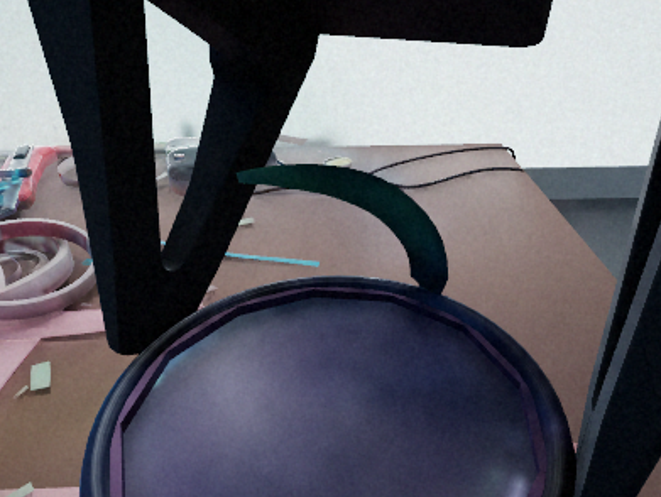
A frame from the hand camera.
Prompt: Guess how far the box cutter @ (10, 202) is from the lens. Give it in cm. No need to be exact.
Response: 43 cm

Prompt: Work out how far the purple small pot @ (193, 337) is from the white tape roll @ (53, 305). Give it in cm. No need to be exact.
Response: 26 cm

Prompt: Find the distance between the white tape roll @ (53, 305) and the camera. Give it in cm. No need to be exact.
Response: 31 cm

